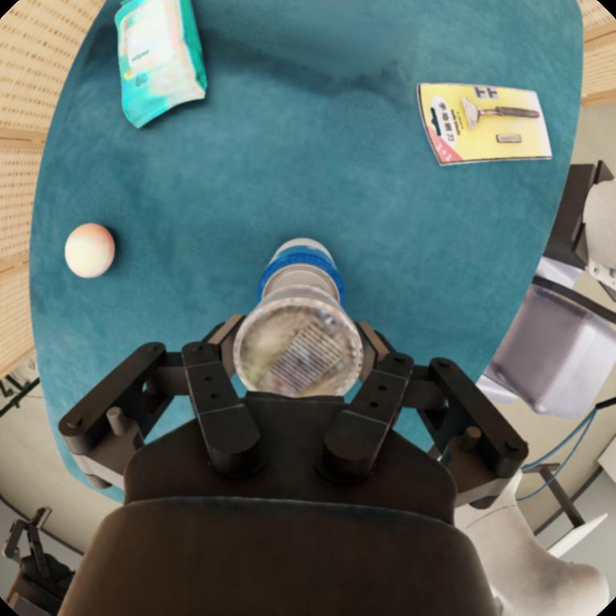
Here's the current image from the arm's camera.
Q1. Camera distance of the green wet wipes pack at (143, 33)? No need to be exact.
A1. 18 cm

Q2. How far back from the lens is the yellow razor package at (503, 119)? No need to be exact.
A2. 24 cm

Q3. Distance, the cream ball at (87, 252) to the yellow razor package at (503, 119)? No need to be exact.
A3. 50 cm

